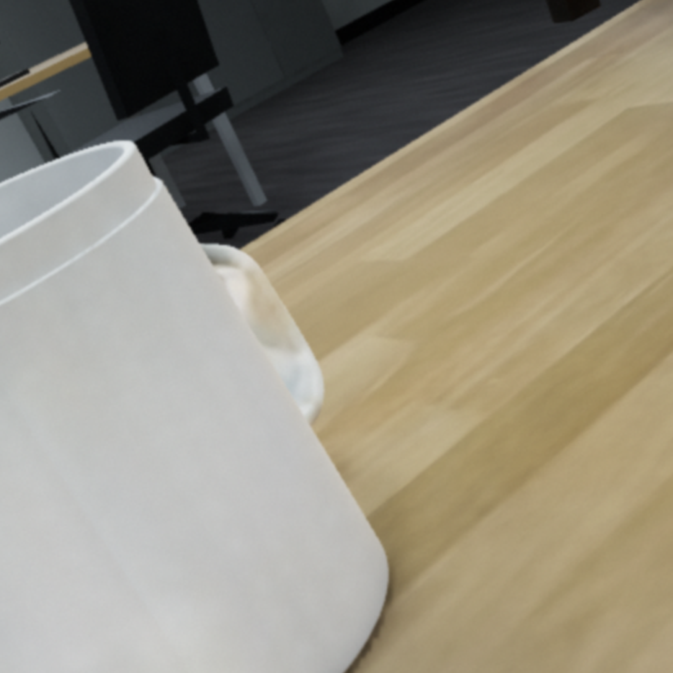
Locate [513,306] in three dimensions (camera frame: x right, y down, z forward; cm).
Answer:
(4.5, -0.7, 27.5)

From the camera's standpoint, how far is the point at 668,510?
0.172 metres

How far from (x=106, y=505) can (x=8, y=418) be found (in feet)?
0.057

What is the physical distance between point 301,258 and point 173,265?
239mm

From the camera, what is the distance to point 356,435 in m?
0.247

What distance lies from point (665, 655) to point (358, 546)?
5.6cm

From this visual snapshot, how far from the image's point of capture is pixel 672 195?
298 mm

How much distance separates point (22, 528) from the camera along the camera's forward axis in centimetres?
14.7

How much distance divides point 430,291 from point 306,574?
0.514 ft

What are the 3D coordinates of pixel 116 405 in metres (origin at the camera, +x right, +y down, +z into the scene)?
(-0.029, 0.010, 0.148)

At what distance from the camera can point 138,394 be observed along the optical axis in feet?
0.491

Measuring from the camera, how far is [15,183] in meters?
0.195

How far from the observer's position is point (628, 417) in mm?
203

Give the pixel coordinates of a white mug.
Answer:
(106,430)

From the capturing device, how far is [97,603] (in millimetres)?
151
